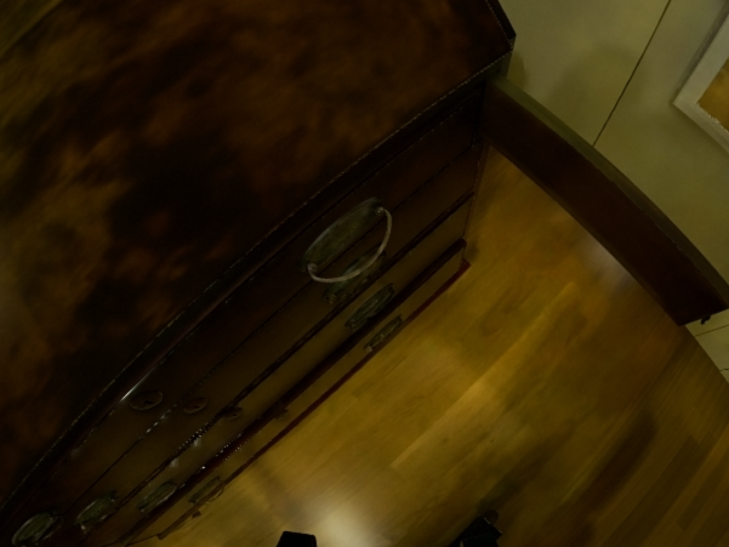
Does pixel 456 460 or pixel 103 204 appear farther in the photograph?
pixel 456 460

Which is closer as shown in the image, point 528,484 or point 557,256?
point 528,484

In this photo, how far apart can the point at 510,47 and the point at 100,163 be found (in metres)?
0.36

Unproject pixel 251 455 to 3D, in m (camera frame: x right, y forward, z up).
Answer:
(-0.252, 0.849, -0.397)

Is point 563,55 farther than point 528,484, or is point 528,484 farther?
point 528,484

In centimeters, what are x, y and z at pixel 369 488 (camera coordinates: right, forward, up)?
(0.6, 97.4, -54.1)

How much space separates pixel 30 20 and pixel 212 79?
0.495 feet

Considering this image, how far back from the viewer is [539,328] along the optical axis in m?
1.05

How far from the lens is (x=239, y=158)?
28.3 cm

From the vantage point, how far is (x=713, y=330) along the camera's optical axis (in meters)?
0.88

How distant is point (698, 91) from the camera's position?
1.676 ft

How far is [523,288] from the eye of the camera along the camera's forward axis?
43.16 inches

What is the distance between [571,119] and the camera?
0.92 meters

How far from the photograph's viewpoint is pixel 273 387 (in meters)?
0.64

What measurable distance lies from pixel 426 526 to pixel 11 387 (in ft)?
3.19

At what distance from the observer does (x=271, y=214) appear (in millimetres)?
302

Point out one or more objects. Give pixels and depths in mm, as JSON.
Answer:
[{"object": "wide drawer", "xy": [385, 286], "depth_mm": 659}]
